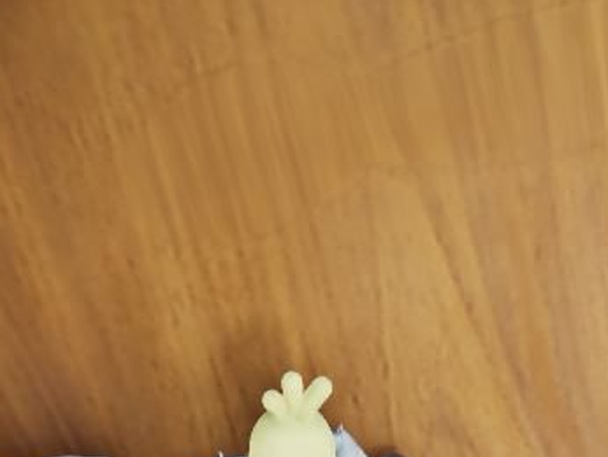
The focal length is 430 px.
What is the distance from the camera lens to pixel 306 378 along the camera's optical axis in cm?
12.1

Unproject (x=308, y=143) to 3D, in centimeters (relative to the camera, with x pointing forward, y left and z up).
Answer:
(10.7, 0.0, 2.1)

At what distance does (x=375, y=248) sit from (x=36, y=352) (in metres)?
0.094

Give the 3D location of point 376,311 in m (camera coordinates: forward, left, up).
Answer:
(0.118, -0.019, -0.022)

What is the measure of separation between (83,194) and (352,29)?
0.077m

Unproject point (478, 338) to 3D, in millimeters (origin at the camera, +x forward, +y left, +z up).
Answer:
(123, -46, -29)

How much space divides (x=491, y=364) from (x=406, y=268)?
0.122 feet

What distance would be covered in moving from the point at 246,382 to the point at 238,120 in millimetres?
70

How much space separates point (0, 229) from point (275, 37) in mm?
83

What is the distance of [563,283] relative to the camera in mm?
122

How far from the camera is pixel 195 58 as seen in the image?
0.100 meters

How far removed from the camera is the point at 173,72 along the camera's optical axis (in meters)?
0.100

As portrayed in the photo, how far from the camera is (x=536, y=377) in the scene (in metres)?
0.127

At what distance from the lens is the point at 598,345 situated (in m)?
0.127

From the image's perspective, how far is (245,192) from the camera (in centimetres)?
10.8

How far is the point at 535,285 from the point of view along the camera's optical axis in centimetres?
12.1

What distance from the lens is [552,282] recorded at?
121 mm
